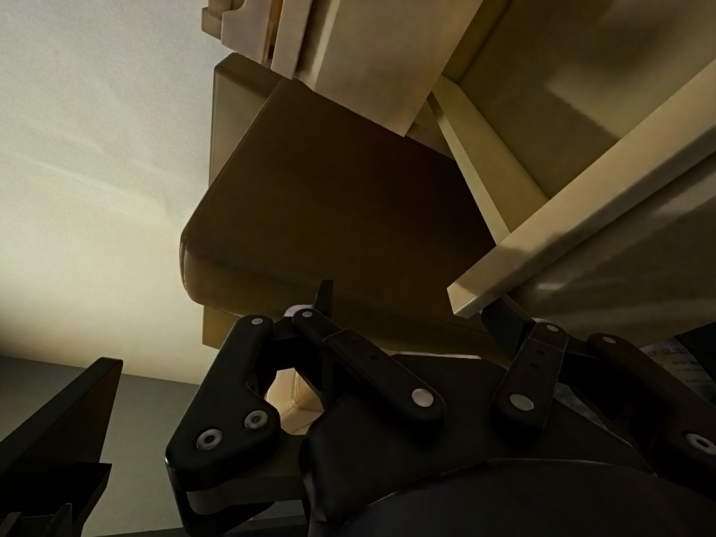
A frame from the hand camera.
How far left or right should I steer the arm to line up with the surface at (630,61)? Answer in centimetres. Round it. Seen from the wrist camera, the surface at (630,61) is offset from the fingertips by 20 cm to the right.
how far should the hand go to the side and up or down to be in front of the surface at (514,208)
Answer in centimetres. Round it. The alignment correction needed for the surface at (514,208) in the gripper's frame is 8 cm to the right and 4 cm up.
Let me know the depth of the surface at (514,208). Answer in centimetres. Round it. The camera sees the surface at (514,208) at a depth of 20 cm.
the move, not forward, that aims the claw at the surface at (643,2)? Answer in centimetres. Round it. Centering the claw on the surface at (643,2) means moving it 21 cm to the right and 20 cm up.
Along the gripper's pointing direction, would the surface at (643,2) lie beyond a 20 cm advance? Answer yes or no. no
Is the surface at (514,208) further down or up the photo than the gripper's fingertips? The surface at (514,208) is further up in the photo.
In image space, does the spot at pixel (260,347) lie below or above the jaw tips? The spot at pixel (260,347) appears below the jaw tips in the camera image.
